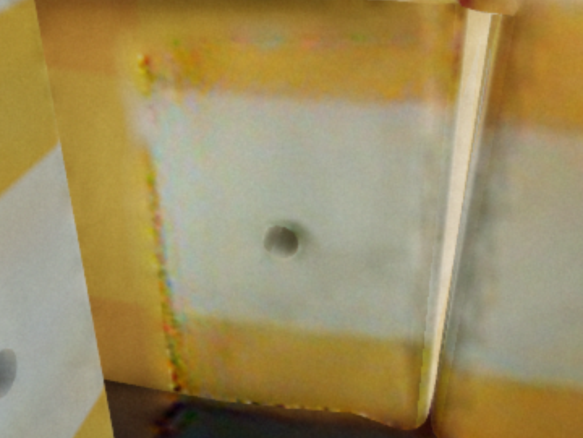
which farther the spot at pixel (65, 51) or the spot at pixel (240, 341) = The spot at pixel (240, 341)
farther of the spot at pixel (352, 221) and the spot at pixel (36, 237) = The spot at pixel (352, 221)
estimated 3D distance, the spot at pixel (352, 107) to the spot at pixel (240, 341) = 4.4 inches
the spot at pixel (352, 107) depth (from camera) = 10.6 inches
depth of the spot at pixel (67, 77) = 11.6 inches
